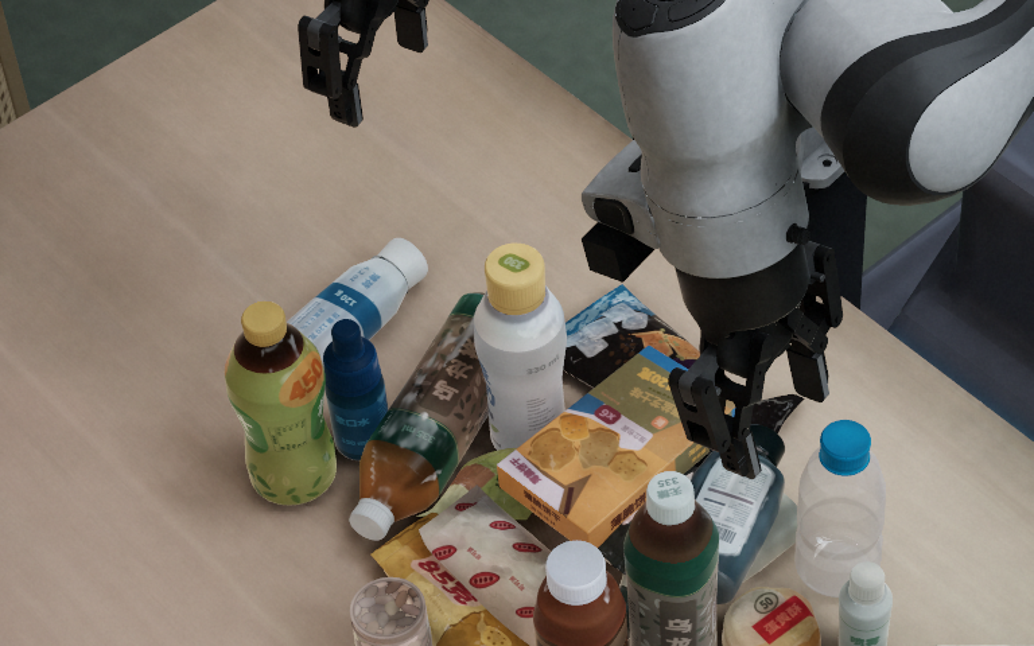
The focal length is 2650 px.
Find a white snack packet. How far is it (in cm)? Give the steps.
Pixel: (473, 543)
Opposite edges: (471, 593), (530, 534)
Apparent size = √((530 - 471)² + (593 - 534)²) = 83 px
True size ≈ 6.1 cm
Depth = focal length × true size / apparent size = 2650 × 6.1 / 83 = 194.8 cm
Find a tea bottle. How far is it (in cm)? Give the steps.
Pixel: (679, 594)
Opposite edges: (626, 572), (717, 572)
Apparent size = 717 - 626 = 91 px
True size ≈ 6.1 cm
Depth = focal length × true size / apparent size = 2650 × 6.1 / 91 = 177.6 cm
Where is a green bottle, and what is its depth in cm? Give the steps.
Pixel: (290, 412)
Opposite edges: (241, 423), (322, 408)
Apparent size = √((322 - 241)² + (423 - 408)²) = 82 px
True size ≈ 6.0 cm
Depth = focal length × true size / apparent size = 2650 × 6.0 / 82 = 193.9 cm
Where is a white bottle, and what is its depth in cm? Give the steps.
Pixel: (516, 351)
Opposite edges: (482, 372), (563, 361)
Apparent size = √((563 - 482)² + (372 - 361)²) = 82 px
True size ≈ 6.0 cm
Depth = focal length × true size / apparent size = 2650 × 6.0 / 82 = 193.9 cm
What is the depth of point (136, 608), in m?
1.926
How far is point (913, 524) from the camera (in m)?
1.935
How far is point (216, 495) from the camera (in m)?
1.990
